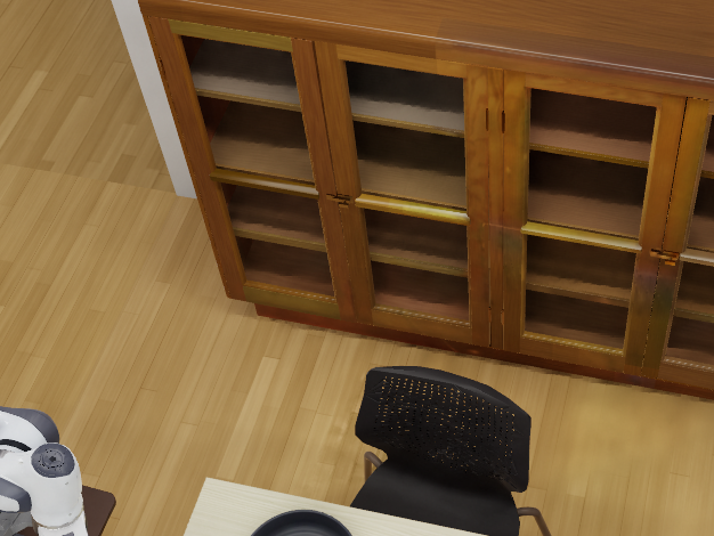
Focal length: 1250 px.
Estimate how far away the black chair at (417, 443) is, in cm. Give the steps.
Real span ≈ 45.3 cm
Endpoints: (354, 430), (528, 466)
Span in pixels = √((528 − 354)² + (466 − 430)²) = 178 px
Distance = focal length × real span ÷ span in pixels = 1250 × 45.3 ÷ 178 = 318.1 cm
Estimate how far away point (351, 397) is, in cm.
395.3
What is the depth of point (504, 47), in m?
2.893
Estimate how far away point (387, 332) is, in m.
4.054
